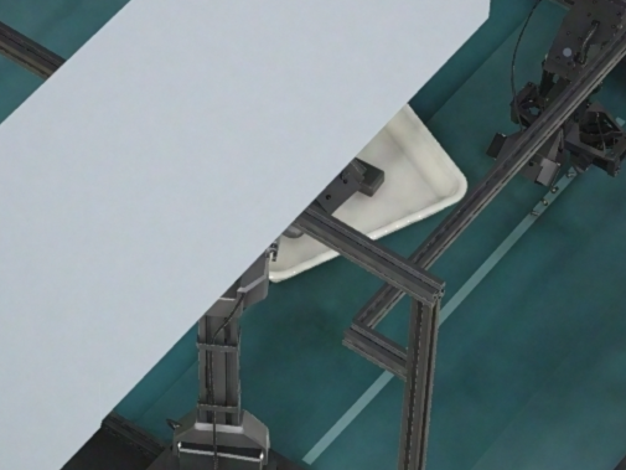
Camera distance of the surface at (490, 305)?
4.41 m
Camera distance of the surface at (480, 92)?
4.62 m
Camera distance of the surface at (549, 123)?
3.65 m
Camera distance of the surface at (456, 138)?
4.57 m
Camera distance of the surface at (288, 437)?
4.29 m
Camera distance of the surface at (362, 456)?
4.27 m
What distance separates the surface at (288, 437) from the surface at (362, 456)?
0.09 m
